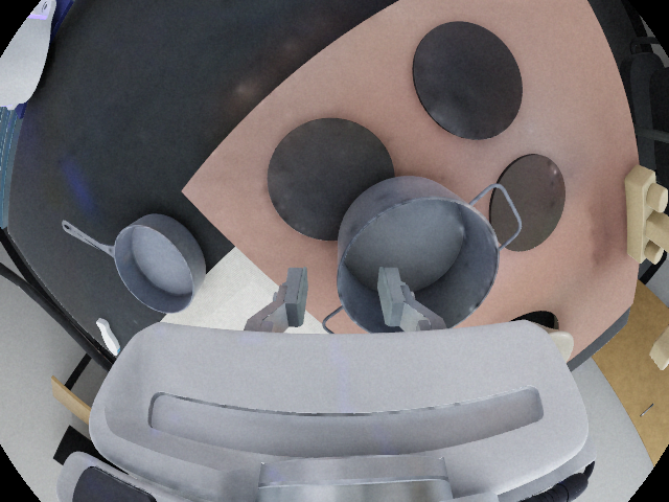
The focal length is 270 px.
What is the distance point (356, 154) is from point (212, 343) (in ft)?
0.517

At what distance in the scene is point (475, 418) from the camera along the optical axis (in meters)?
0.069

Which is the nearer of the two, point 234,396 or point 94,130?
point 234,396

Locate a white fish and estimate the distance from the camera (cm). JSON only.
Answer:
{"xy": [107, 335], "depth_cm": 35.3}

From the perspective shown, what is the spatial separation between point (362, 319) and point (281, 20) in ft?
0.868

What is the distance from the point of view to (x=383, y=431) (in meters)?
0.069

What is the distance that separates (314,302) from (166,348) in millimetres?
176

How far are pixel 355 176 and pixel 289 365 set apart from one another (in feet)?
0.487

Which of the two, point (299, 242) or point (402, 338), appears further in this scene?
point (299, 242)

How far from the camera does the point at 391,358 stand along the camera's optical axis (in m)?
0.093

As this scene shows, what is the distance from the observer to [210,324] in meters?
0.334

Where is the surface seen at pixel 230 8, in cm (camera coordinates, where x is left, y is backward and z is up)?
(9.6, -15.9, 22.3)

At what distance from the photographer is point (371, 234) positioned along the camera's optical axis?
0.216m

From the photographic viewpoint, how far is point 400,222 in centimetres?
21.1

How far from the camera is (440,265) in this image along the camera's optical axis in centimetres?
23.0

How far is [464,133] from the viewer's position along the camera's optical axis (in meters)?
0.177

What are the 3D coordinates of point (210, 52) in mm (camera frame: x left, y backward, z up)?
(115, -180, 184)

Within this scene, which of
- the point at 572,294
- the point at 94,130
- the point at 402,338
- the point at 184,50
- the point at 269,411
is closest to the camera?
the point at 269,411

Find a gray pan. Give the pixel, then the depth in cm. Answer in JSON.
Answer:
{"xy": [156, 273], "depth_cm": 29.2}
